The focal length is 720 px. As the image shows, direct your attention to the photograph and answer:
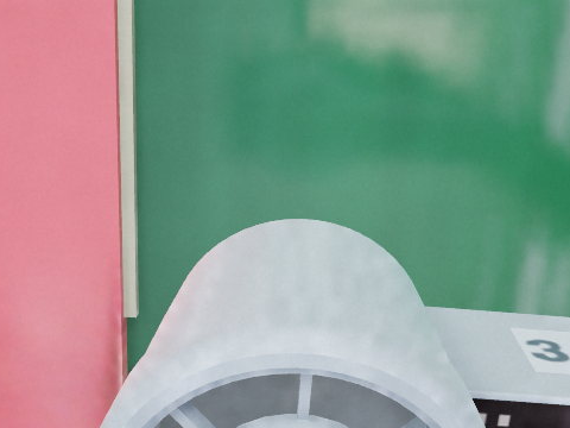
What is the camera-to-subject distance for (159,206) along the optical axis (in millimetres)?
259

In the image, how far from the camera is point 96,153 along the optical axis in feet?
0.807

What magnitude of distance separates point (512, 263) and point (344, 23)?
0.106 m

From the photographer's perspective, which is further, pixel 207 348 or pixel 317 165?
pixel 317 165

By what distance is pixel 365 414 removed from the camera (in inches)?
4.55

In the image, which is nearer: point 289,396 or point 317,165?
point 289,396

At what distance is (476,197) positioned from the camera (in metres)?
0.255

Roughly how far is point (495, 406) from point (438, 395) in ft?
0.080

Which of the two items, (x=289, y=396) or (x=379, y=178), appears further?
(x=379, y=178)

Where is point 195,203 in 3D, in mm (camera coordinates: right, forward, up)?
(-32, 259, 4)

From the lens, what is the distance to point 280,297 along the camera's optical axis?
9.9 cm

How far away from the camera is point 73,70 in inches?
9.36

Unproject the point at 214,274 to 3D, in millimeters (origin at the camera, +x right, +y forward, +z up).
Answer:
(-12, 121, -10)

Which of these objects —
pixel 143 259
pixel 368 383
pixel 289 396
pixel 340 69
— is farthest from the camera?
pixel 143 259

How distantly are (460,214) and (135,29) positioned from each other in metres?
0.129

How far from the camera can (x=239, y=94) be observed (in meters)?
0.246

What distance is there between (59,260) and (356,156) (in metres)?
0.111

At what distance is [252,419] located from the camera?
0.382 feet

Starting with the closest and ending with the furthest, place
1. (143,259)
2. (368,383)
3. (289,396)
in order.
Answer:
(368,383) → (289,396) → (143,259)

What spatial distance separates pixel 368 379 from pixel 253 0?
175 mm

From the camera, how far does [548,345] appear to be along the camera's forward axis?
0.125 metres

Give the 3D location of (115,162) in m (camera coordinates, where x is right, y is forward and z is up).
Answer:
(-0.057, 0.247, 0.017)
